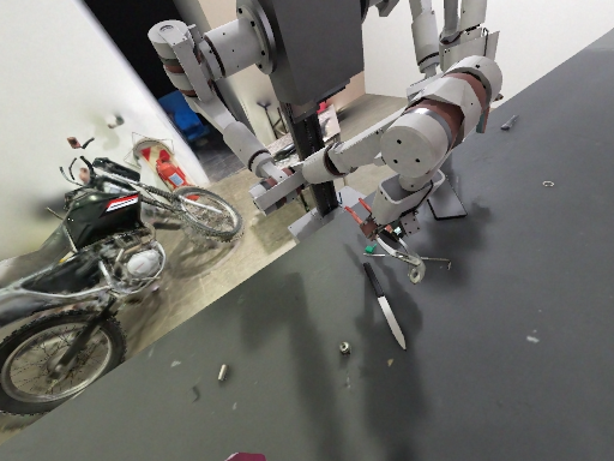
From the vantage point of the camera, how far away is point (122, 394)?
482 millimetres

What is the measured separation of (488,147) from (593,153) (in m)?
0.215

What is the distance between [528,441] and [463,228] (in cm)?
37.6

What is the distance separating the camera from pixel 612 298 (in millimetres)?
352

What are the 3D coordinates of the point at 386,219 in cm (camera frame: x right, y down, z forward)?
(12.7, -1.8, 33.3)

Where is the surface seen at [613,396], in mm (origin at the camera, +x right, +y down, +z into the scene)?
(422, 229, 287)

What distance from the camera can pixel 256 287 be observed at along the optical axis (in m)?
0.568

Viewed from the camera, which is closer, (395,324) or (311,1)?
(395,324)

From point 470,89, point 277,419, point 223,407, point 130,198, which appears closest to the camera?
point 470,89

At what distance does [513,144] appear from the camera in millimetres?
639

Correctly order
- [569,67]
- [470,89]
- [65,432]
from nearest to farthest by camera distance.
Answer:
[470,89] < [65,432] < [569,67]

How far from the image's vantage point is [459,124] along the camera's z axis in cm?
15.2

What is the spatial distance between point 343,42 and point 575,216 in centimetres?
72.8

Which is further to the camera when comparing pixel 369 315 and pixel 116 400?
pixel 116 400

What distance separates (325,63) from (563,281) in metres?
0.763

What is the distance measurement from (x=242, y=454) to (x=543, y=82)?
139.2cm

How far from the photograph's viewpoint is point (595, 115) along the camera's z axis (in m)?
0.621

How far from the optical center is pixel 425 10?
0.625m

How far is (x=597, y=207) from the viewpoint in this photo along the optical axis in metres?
0.453

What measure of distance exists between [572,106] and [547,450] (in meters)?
0.966

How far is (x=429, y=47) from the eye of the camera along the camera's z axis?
635mm

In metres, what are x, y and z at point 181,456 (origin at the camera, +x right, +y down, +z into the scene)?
(-0.227, 0.410, 0.378)

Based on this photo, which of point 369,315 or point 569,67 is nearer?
point 369,315
